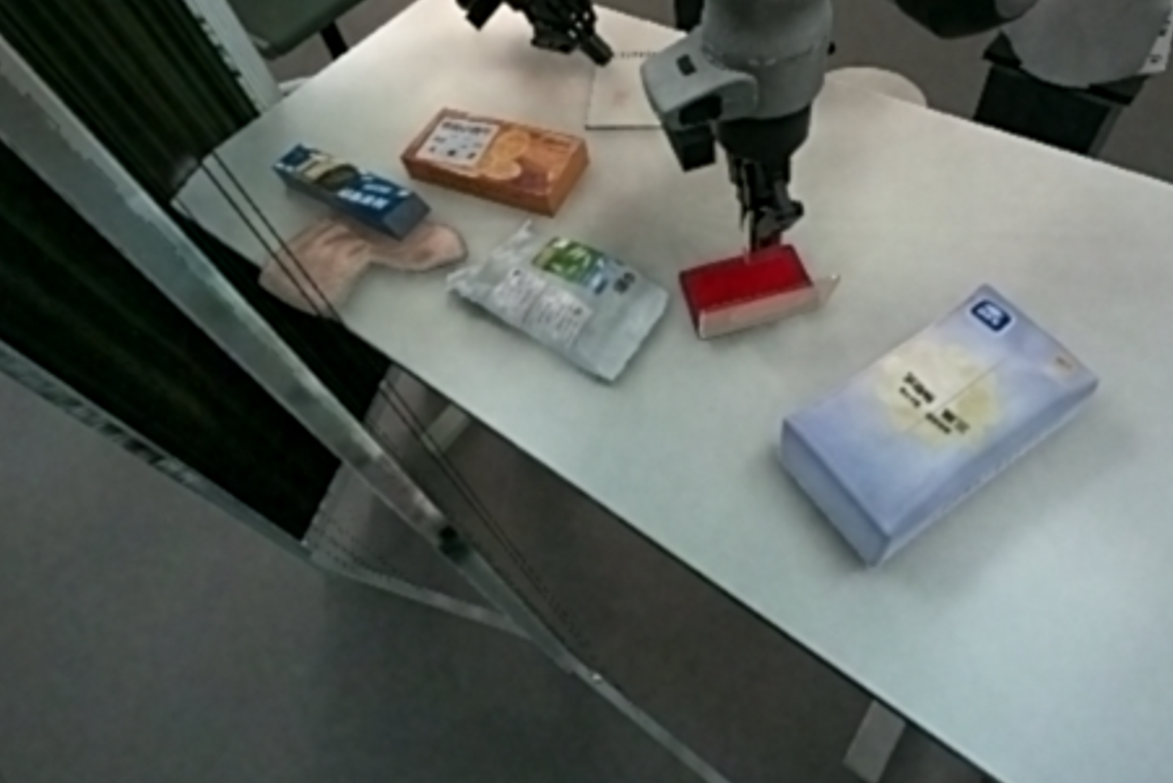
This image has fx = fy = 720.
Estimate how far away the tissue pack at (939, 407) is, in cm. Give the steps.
Real size: about 22.5 cm
Edge pixels: (816, 502), (1042, 329)
Size in pixels = sqrt((1042 - 816)^2 + (502 - 329)^2) = 285 px
Depth = focal length * real size / size in pixels = 720 * 22.5 / 285 = 56.8 cm
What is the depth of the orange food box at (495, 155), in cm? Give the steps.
Real size: about 10.1 cm
Edge pixels: (485, 200), (504, 122)
Size in pixels = sqrt((504 - 485)^2 + (200 - 122)^2) = 80 px
Depth = focal length * real size / size in pixels = 720 * 10.1 / 80 = 90.9 cm
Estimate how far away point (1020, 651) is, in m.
0.518
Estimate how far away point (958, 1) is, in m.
0.413
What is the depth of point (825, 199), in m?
0.792
